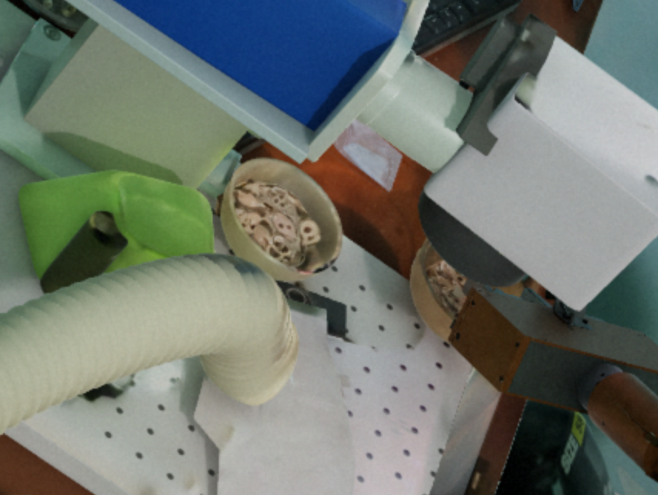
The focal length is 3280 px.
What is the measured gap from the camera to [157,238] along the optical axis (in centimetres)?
223.0

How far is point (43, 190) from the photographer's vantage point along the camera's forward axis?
2.28 m

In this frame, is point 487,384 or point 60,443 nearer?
point 60,443

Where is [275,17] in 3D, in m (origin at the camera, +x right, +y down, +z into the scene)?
(-0.034, -0.146, 2.086)

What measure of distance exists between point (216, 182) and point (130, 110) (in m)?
0.13

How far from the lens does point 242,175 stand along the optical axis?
2386 mm

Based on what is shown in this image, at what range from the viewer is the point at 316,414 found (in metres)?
2.28

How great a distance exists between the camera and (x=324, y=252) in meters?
2.40

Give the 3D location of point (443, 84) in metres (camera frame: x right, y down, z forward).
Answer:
(0.073, -0.105, 2.112)

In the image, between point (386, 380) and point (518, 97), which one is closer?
point (518, 97)

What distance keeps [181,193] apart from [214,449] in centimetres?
17.8

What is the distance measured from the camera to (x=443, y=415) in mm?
2403

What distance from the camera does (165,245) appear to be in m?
2.23

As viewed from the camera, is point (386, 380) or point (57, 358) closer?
point (57, 358)

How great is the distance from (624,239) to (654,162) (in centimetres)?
5.7

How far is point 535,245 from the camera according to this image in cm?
212.3

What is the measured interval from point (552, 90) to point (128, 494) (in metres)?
0.39
